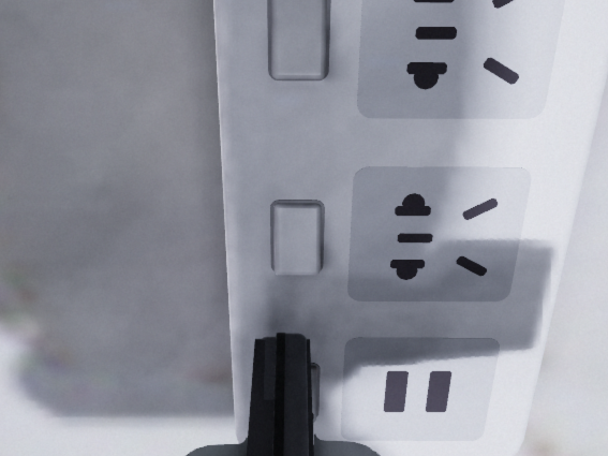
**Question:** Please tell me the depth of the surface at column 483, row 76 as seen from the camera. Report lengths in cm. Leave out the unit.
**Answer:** 12.9

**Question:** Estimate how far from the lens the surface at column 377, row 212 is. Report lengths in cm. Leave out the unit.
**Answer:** 14.3

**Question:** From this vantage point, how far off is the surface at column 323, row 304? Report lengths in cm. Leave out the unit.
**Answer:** 15.4

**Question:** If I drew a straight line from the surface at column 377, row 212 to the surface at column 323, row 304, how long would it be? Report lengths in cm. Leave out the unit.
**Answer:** 2.5

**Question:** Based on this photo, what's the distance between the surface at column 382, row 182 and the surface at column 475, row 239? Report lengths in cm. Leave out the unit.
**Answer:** 2.4

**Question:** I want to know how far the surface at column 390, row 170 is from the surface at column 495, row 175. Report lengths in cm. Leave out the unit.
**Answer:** 2.1

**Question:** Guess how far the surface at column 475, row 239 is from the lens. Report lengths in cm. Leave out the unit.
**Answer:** 14.6

